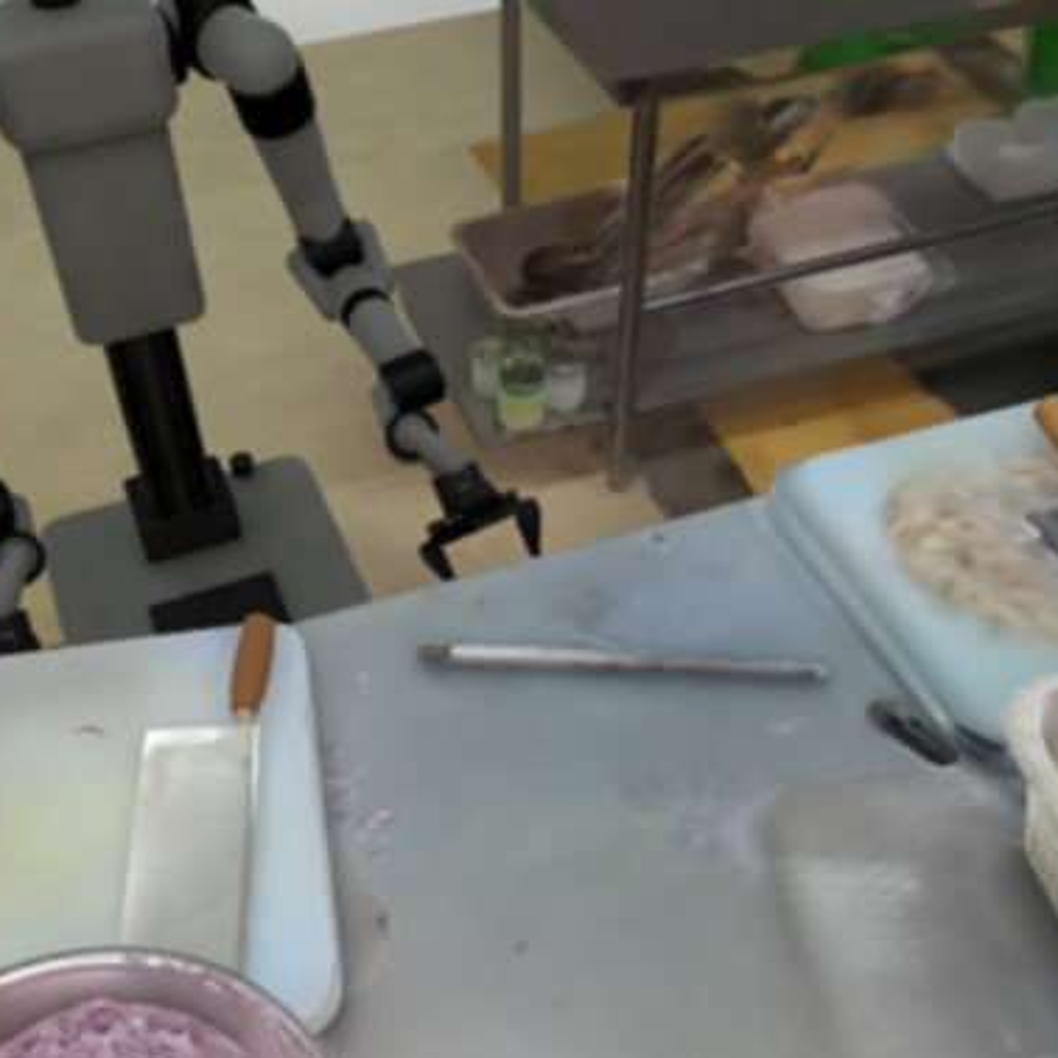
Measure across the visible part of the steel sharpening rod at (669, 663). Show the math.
Actual span: about 32.5 cm
Opposite edges: (419, 651), (828, 671)
Span in the image = sqrt((828 - 419)^2 + (671 - 651)^2) = 409 px
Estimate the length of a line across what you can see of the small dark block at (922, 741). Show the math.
Actual span: about 7.4 cm
Opposite edges: (871, 702), (952, 764)
Span in the image = sqrt((952 - 871)^2 + (764 - 702)^2) = 102 px
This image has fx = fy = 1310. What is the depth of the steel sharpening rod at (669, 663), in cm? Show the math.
Distance from the camera = focal length * actual span / span in the image = 1310 * 32.5 / 409 = 104.1 cm
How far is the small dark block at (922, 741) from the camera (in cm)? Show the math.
Distance from the camera = focal length * actual span / span in the image = 1310 * 7.4 / 102 = 95.0 cm
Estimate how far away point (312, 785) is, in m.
0.957
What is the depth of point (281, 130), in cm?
144.5
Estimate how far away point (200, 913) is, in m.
0.881
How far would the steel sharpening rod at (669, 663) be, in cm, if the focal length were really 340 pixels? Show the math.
Distance from the camera = focal length * actual span / span in the image = 340 * 32.5 / 409 = 27.0 cm
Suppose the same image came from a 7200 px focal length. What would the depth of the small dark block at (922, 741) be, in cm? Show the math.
Distance from the camera = focal length * actual span / span in the image = 7200 * 7.4 / 102 = 522.4 cm
